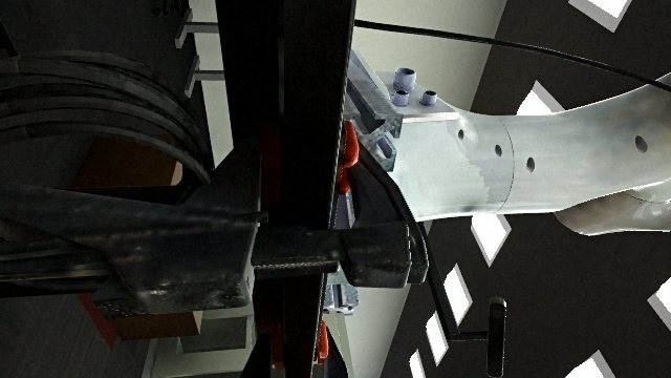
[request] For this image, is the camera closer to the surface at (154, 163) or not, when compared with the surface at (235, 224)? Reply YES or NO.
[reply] NO
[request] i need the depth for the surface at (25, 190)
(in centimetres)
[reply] 19.0
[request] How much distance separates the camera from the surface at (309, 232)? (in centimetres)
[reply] 19.4
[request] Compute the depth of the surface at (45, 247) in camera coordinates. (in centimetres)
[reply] 17.3
